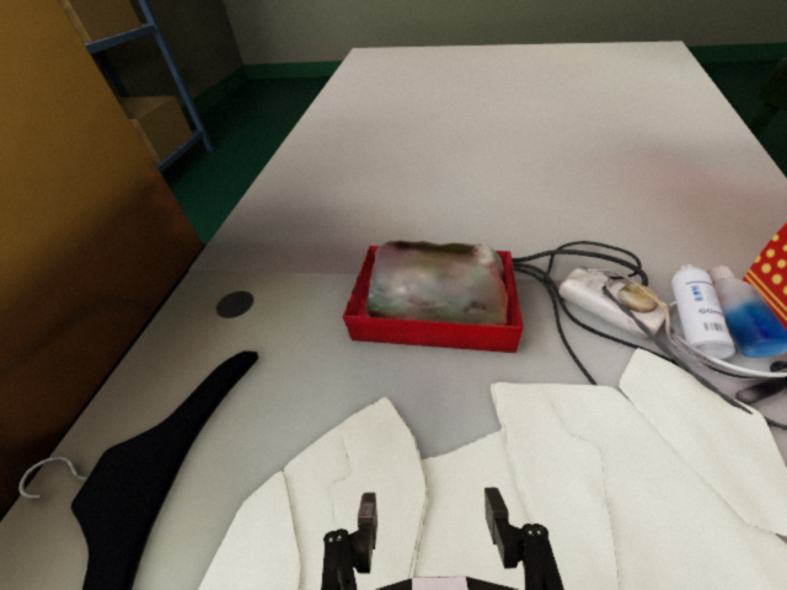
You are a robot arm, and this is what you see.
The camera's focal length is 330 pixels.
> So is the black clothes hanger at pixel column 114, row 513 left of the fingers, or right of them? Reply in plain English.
Confirmed: left.
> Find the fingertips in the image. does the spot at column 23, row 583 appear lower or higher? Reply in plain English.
In the image, the spot at column 23, row 583 appears lower than the fingertips.
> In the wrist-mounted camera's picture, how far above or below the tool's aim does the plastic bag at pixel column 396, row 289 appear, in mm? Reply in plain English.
Offset is 92 mm up.
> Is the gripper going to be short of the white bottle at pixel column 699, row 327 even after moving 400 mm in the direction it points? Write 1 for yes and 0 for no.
0
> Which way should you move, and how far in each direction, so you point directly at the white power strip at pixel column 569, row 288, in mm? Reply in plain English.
209 mm right and 89 mm up, roughly.
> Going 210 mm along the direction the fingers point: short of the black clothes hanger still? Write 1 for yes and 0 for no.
0
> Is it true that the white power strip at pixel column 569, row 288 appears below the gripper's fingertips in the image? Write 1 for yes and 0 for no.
0.
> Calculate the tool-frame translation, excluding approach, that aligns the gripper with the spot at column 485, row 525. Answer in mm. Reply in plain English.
Go 57 mm right and 102 mm down.
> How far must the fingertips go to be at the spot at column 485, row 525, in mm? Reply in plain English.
About 156 mm straight-line.
